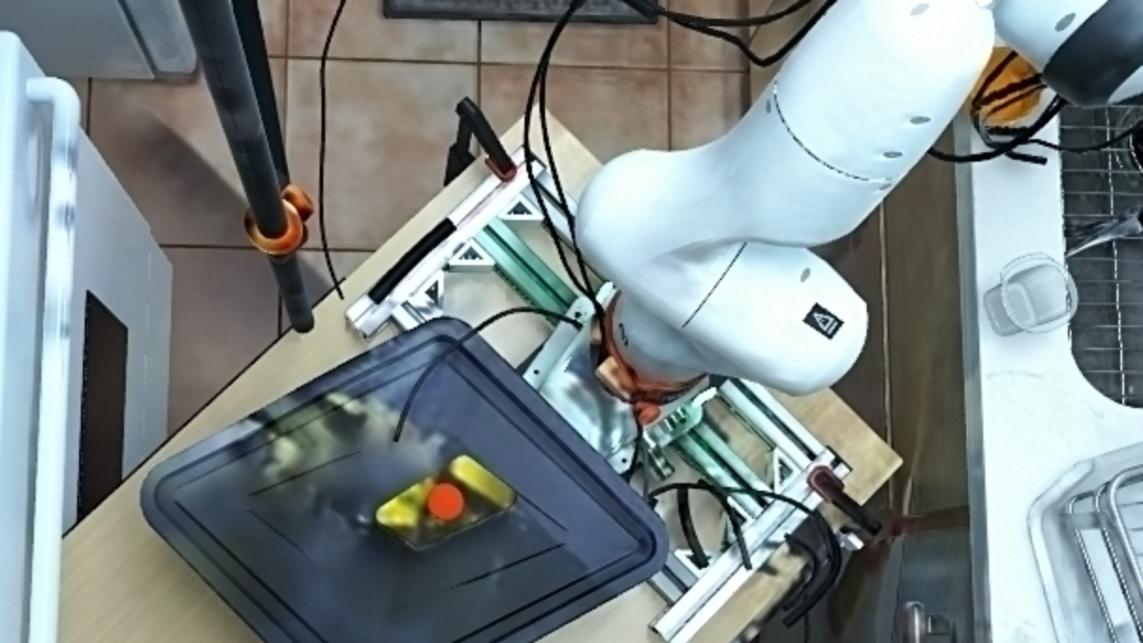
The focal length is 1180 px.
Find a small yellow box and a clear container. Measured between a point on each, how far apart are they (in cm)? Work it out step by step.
Small yellow box: at (425, 525), depth ~ 103.8 cm
Clear container: at (1048, 299), depth ~ 112.1 cm
Offset across the image ~ 62.7 cm
Depth offset = 112.1 - 103.8 = 8.3 cm
Straight-line distance = sqrt(offset across the image**2 + depth offset**2) = sqrt(62.7**2 + 8.3**2) = 63.2 cm
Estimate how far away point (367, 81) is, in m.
2.08
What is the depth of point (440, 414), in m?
1.10
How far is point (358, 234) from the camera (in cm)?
204.9
